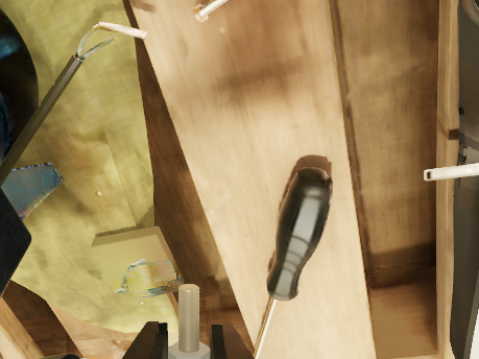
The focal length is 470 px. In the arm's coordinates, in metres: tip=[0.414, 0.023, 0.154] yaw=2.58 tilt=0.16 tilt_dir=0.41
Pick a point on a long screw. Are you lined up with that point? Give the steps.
Long screw: at (202, 10)
Where the gripper would land: (220, 72)
Gap right in the image ≈ -0.010 m
Gap up in the image ≈ 0.034 m
Image right, in the arm's axes = (cos(yaw), sin(yaw)) = (cos(2.58), sin(2.58)) = (-0.846, 0.533)
Image up, in the arm's axes = (-sin(yaw), cos(yaw)) = (-0.533, -0.846)
Move = gap right · image right + gap up · image up = -0.010 · (-0.846, 0.533) + 0.034 · (-0.533, -0.846) = (-0.010, -0.034) m
New position = tip + move = (0.414, 0.023) + (-0.010, -0.034) = (0.404, -0.011) m
Length of the move = √((-0.010)² + (-0.034)²) = 0.035 m
Lined up (within 0.02 m)? 0.035 ≥ 0.02, so no
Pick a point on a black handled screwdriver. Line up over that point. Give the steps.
Black handled screwdriver: at (304, 226)
Where the gripper would land: (220, 72)
Gap right in the image ≈ 0.053 m
Gap up in the image ≈ -0.082 m
Image right, in the arm's axes = (cos(yaw), sin(yaw)) = (cos(2.58), sin(2.58)) = (-0.846, 0.533)
Image up, in the arm's axes = (-sin(yaw), cos(yaw)) = (-0.533, -0.846)
Move = gap right · image right + gap up · image up = 0.053 · (-0.846, 0.533) + (-0.082) · (-0.533, -0.846) = (-0.001, 0.098) m
New position = tip + move = (0.414, 0.023) + (-0.001, 0.098) = (0.413, 0.121) m
Length of the move = √((-0.001)² + 0.098²) = 0.098 m
Already lined up (within 0.02 m)? 0.098 ≥ 0.02, so no
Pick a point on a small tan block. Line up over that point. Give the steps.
Small tan block: at (122, 265)
Where the gripper would land: (220, 72)
Gap right in the image ≈ -0.063 m
Gap up in the image ≈ -0.135 m
Image right, in the arm's axes = (cos(yaw), sin(yaw)) = (cos(2.58), sin(2.58)) = (-0.846, 0.533)
Image up, in the arm's axes = (-sin(yaw), cos(yaw)) = (-0.533, -0.846)
Move = gap right · image right + gap up · image up = -0.063 · (-0.846, 0.533) + (-0.135) · (-0.533, -0.846) = (0.125, 0.081) m
New position = tip + move = (0.414, 0.023) + (0.125, 0.081) = (0.539, 0.104) m
Length of the move = √(0.125² + 0.081²) = 0.149 m
Already lined up (within 0.02 m)? 0.149 ≥ 0.02, so no
